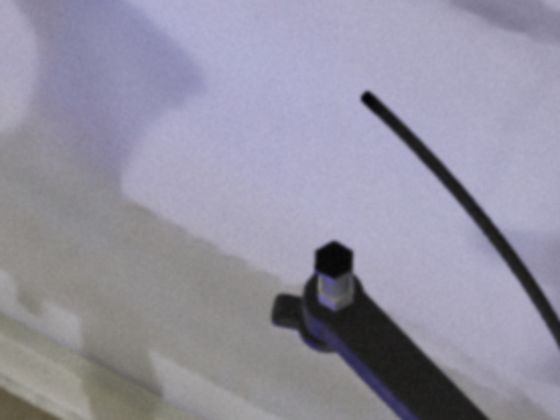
the surface at 524,228 depth (from camera):
109.4 cm
the surface at 329,25 depth from viewpoint:
100.4 cm
the surface at 252,268 or the surface at 262,90 in front:
the surface at 262,90
the surface at 323,232 depth (from camera):
125.3 cm
the surface at 451,315 range from camera:
126.4 cm
the surface at 161,1 z-depth:
108.1 cm
